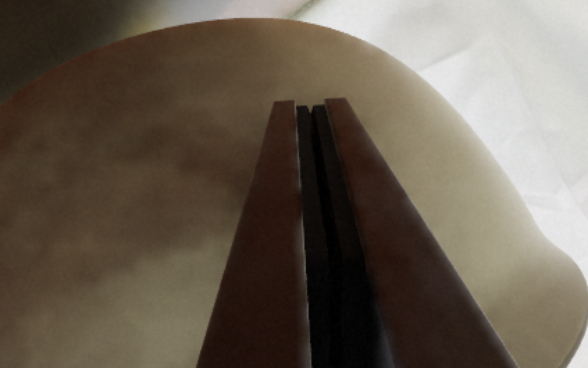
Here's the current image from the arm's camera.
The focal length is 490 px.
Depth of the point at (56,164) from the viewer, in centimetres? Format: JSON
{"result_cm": 10.6}
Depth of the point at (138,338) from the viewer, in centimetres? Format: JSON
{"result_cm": 8.9}
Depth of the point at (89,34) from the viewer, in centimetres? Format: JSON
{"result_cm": 16.2}
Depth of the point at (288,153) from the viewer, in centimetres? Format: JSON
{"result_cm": 6.4}
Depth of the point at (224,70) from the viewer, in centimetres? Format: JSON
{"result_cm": 11.8}
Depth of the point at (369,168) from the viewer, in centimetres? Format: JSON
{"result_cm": 5.8}
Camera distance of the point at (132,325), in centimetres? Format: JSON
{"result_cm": 9.0}
